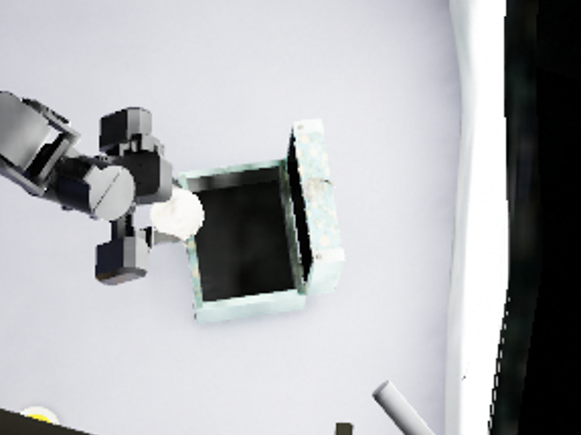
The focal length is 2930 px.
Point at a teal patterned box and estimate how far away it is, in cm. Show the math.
Location: (233, 270)
Edge pixels: (252, 163), (273, 313)
Span in the image = √((273 − 252)² + (313 − 163)²) = 151 px
Real span ≈ 16.7 cm
Depth = focal length × real span / span in the image = 2930 × 16.7 / 151 = 324.0 cm
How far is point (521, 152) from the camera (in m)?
2.927
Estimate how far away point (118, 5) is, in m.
3.402
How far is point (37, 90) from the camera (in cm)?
335.6
